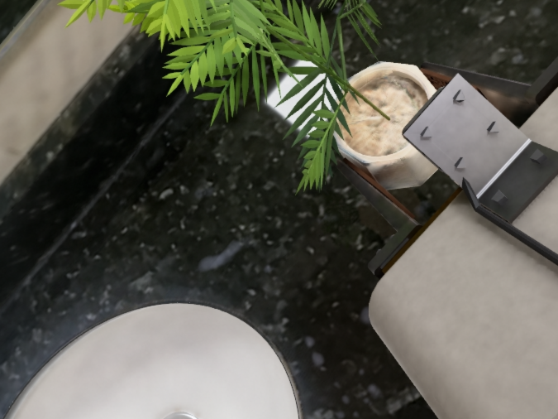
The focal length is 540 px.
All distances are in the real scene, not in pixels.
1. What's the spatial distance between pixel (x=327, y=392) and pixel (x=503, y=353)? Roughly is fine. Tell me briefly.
roughly 29 centimeters
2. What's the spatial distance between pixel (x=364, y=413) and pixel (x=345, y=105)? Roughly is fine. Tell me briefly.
roughly 26 centimeters
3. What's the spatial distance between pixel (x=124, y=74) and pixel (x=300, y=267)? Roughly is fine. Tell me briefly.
roughly 20 centimeters
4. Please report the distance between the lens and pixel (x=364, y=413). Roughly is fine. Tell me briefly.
It's 42 centimeters away.
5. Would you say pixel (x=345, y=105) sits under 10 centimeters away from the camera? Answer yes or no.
No.
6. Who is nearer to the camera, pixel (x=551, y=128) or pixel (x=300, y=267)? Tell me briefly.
The closer one is pixel (x=551, y=128).
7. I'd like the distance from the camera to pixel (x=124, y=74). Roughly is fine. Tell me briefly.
Around 41 centimeters.
